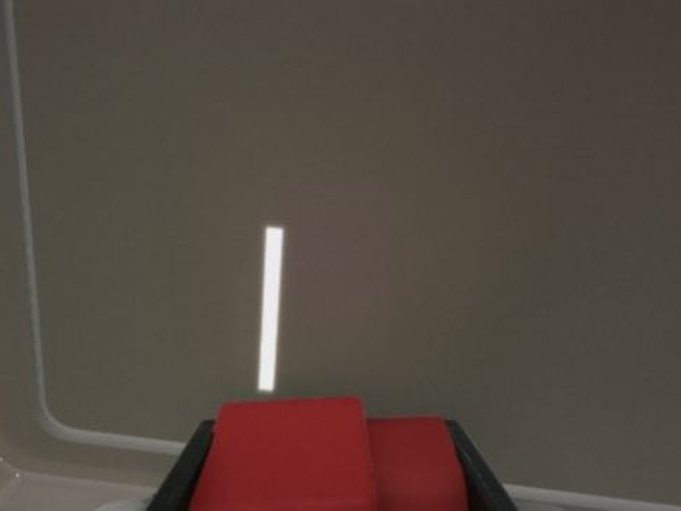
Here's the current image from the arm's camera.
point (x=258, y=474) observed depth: 76 mm.
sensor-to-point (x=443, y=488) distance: 76 mm.
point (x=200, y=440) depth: 85 mm.
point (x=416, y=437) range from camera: 87 mm.
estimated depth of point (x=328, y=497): 71 mm.
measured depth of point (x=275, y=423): 90 mm.
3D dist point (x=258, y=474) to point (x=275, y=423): 15 mm.
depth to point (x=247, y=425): 90 mm.
